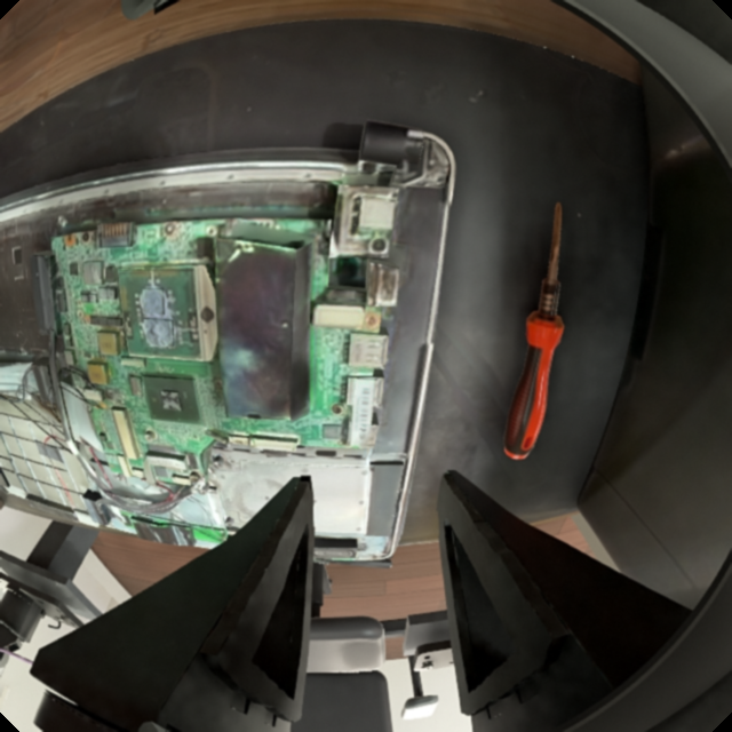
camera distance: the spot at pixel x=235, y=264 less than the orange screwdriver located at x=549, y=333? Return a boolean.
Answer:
true
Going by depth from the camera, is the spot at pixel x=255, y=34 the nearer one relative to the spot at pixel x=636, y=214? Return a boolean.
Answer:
true
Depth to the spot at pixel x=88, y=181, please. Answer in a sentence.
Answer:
The camera is 107 mm from the spot at pixel x=88, y=181.
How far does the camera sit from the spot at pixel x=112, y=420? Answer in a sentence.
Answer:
The camera is 145 mm from the spot at pixel x=112, y=420.
